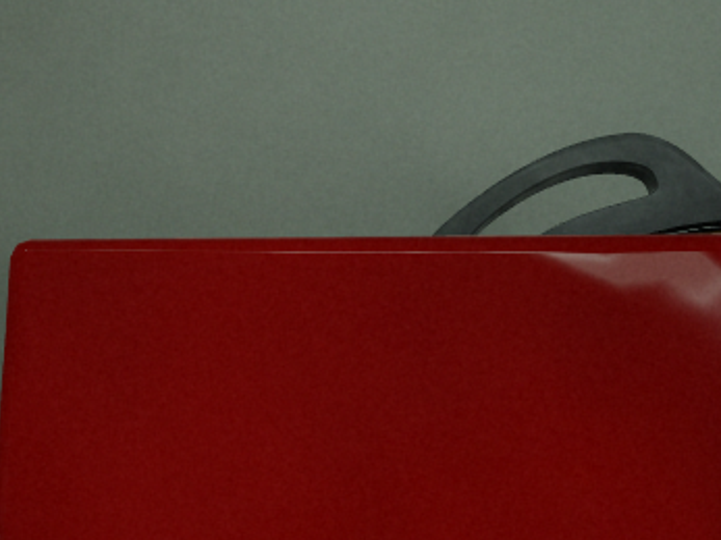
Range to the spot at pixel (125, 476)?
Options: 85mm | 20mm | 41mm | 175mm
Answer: 85mm
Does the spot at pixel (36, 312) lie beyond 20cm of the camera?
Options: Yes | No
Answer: No
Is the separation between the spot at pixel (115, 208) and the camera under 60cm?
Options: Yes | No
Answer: Yes
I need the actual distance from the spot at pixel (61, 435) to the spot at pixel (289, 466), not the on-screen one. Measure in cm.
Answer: 1.8cm
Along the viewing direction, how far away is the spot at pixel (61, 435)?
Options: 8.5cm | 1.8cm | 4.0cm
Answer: 8.5cm
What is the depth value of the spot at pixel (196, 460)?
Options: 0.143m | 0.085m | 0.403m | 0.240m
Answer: 0.085m
